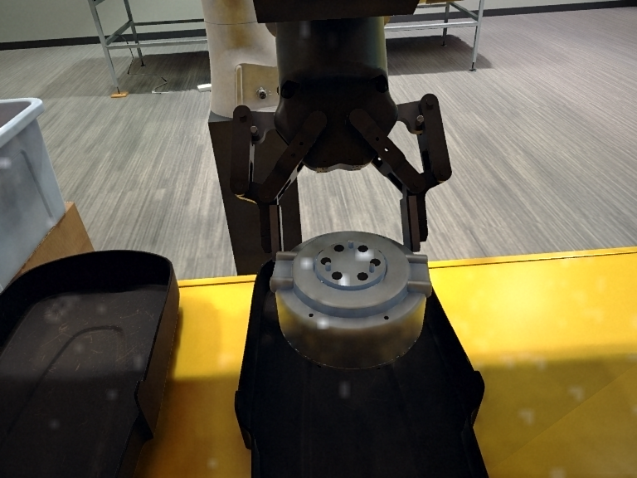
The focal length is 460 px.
How do the grey metal cylinder @ x=343, y=293 and pixel x=388, y=102 compare, which is closer to the camera? Tell me briefly.
Looks like the grey metal cylinder @ x=343, y=293.
Give me the depth of pixel x=576, y=395. Report lengths in cm. Answer in a sentence.
It's about 32.3 cm away.
Pixel x=341, y=61 — depth (cm)? Answer in a sentence.
That's 28.2 cm.
Who's closer to the camera, pixel x=3, y=271 or pixel x=505, y=363? Tell me briefly.
Closer: pixel x=505, y=363
What's the range from the camera to pixel x=164, y=337 (cm)? Tell me briefly.
Roughly 33.4 cm from the viewpoint.
Along the viewing direction, how far away is pixel x=390, y=320 (cm)? Tell me briefly.
Roughly 25.6 cm.
distance from pixel x=164, y=337 to the grey metal cylinder @ x=343, y=293 (cm)? Tell me briefly.
Around 14.9 cm, point to point.
